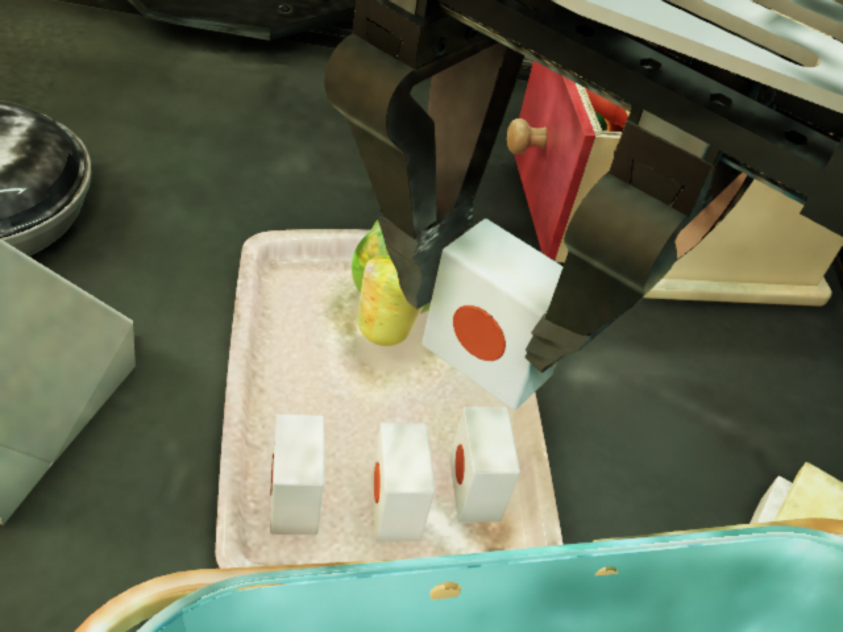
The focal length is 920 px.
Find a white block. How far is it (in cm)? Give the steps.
Pixel: (403, 500)
Edges: (403, 422), (403, 541)
Span in pixels = 541 - 422 = 119 px
Physical span ≈ 5.1 cm
Depth = focal length · physical span / span in pixels = 920 · 5.1 / 119 = 39.4 cm
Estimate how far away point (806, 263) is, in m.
0.533
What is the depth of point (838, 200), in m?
0.158
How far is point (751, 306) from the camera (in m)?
0.544
